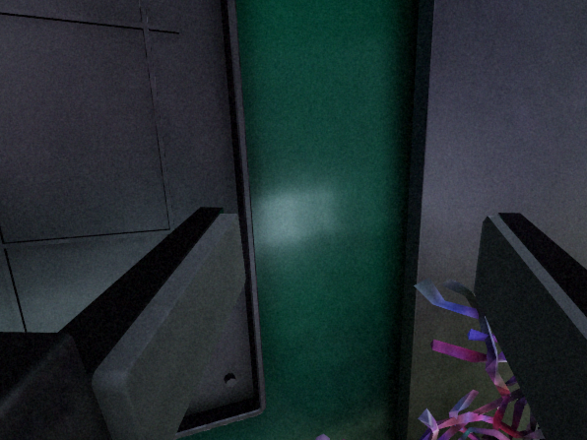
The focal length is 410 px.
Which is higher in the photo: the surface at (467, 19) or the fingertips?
the surface at (467, 19)
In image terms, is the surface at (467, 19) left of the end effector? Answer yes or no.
no
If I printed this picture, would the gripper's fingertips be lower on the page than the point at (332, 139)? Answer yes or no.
yes
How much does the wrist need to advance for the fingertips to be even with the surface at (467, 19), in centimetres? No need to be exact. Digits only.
7
